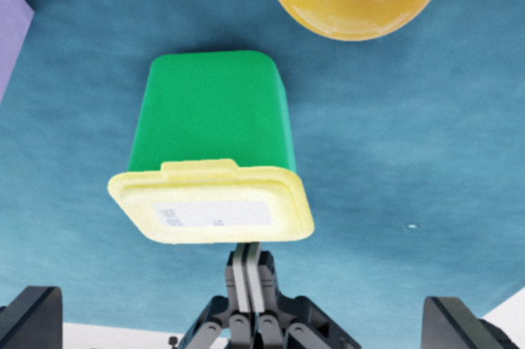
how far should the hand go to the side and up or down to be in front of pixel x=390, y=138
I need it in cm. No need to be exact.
9 cm right, then 2 cm up
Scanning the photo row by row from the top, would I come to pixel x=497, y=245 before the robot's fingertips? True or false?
true
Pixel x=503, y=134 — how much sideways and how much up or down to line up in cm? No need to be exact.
15 cm right, then 2 cm up
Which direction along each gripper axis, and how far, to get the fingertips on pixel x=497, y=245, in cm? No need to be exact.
20 cm right, then 8 cm down, then 32 cm forward
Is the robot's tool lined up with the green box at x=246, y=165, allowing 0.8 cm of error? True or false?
false
